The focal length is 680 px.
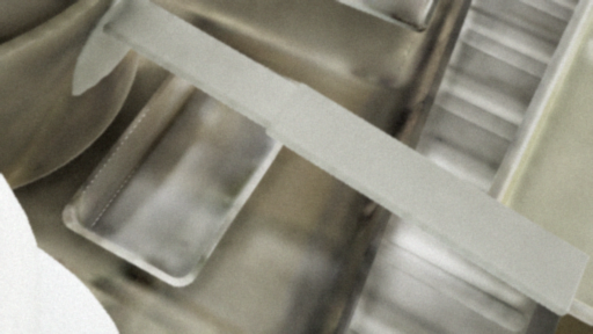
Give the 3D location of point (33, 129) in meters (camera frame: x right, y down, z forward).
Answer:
(-0.105, -0.015, 0.271)

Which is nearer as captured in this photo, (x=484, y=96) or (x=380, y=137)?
(x=380, y=137)

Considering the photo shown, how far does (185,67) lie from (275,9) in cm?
16.4

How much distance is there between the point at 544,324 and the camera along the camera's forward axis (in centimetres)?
31.9

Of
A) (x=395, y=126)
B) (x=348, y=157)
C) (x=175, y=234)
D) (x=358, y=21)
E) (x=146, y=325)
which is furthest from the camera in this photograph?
(x=358, y=21)

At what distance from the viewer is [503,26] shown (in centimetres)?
40.3

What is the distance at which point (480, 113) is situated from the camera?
0.371 m

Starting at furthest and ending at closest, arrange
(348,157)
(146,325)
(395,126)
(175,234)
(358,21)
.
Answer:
(358,21) > (395,126) > (175,234) > (146,325) > (348,157)

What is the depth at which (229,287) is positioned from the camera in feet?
1.015

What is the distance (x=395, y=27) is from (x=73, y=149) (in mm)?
193

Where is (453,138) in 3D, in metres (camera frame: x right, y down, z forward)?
(0.084, -0.015, 0.364)

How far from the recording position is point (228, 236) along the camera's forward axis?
1.053 ft

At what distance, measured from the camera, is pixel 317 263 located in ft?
1.044

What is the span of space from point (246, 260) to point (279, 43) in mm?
129

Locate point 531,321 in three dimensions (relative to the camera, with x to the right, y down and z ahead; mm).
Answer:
(111, 73, 319)

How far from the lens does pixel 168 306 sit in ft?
0.993

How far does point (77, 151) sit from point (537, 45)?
0.871 feet

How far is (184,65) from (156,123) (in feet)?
0.336

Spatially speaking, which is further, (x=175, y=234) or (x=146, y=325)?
(x=175, y=234)

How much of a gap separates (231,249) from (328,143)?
0.106 m

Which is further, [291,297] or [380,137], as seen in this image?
[291,297]

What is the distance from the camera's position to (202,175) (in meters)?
0.334

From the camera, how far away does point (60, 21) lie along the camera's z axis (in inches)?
8.50
